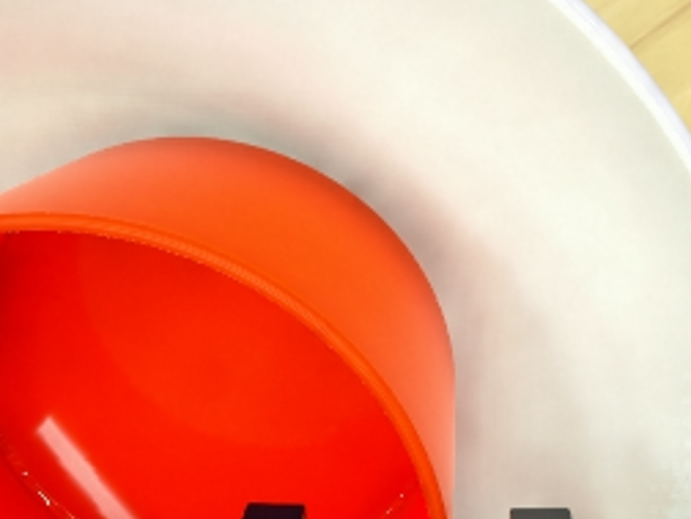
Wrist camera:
camera-nearest of the spot at column 632, row 369 and the spot at column 141, row 122 - The spot at column 632, row 369.
viewer distance to the spot at column 58, row 275 - 150mm.
distance the spot at column 632, row 369 to the spot at column 141, row 122 - 84mm.
Euclidean the spot at column 58, row 275–the spot at column 174, row 124 - 33mm.
distance the spot at column 196, row 295 to the spot at column 324, row 212 - 36mm.
camera-to-spot at column 196, row 295 distance - 148mm.
range to the spot at column 324, row 212 - 122mm.
